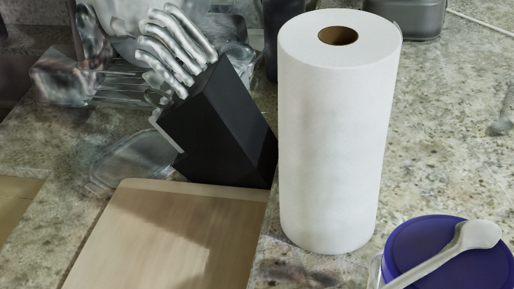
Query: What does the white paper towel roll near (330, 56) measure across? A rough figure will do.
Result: 5 inches.
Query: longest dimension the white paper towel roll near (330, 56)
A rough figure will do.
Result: 12 inches.
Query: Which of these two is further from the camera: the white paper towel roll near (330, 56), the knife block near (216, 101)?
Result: The knife block.
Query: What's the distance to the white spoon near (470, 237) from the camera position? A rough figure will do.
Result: 20 inches.
